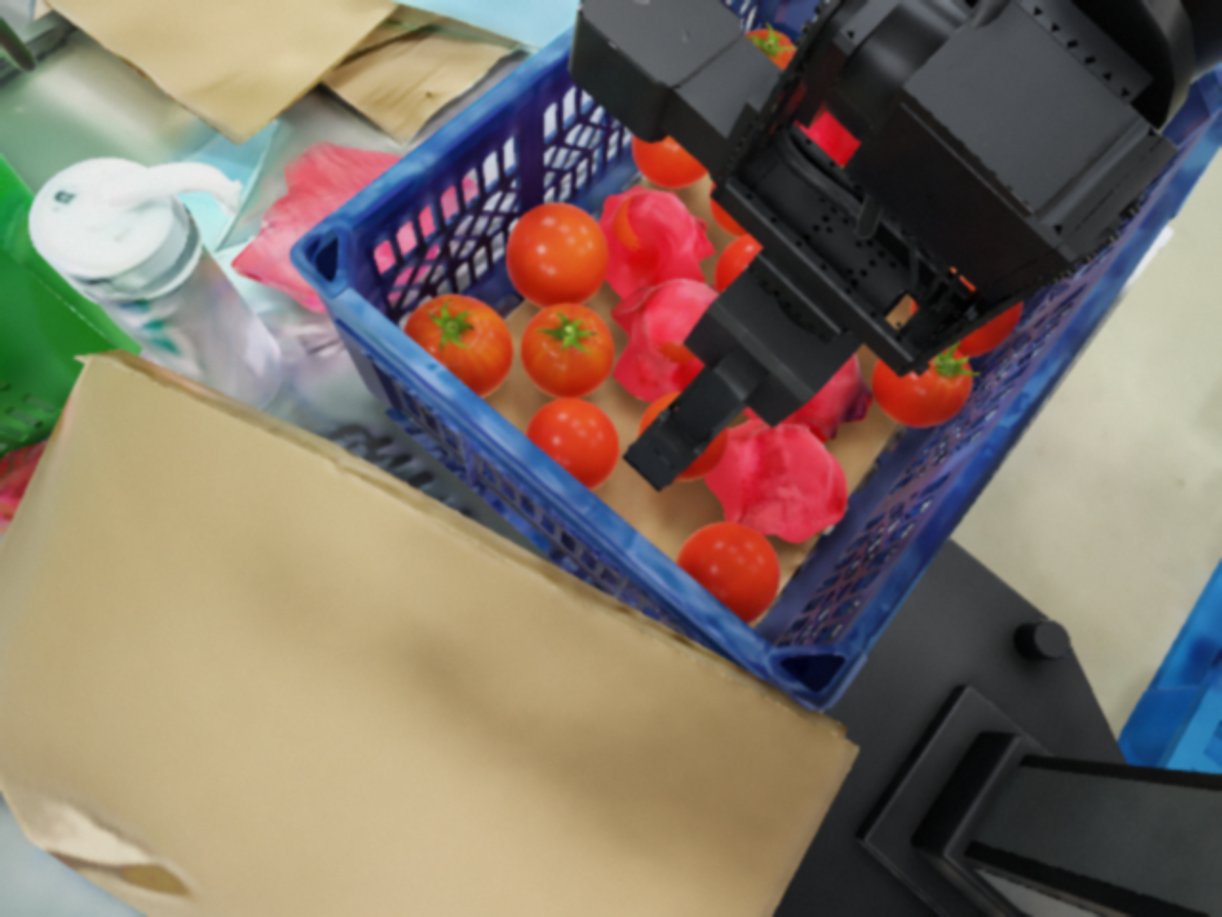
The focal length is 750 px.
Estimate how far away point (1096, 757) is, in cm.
100.5
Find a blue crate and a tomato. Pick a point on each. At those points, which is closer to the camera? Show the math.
Blue crate: at (340, 256), depth ~ 37.9 cm
Tomato: at (541, 245), depth ~ 49.1 cm
Comparison: 37.9 < 49.1
Closer: blue crate
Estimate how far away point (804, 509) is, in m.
0.480
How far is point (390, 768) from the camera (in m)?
0.382
